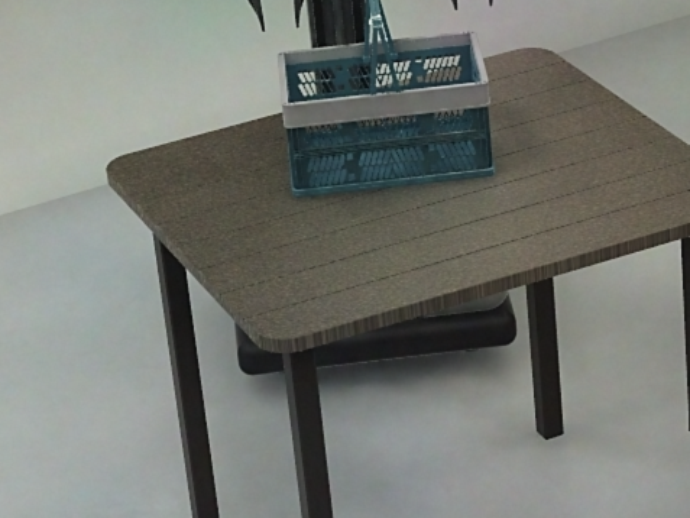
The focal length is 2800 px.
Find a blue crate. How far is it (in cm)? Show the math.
Location: (417, 159)
Edges: (282, 103), (488, 80)
Size in pixels = √((488 − 282)² + (103 − 80)²) = 207 px
True size ≈ 29.9 cm
Distance = focal length × true size / size in pixels = 2800 × 29.9 / 207 = 404.4 cm
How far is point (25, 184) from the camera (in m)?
5.827
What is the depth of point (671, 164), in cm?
404.1
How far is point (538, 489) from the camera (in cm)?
455.1
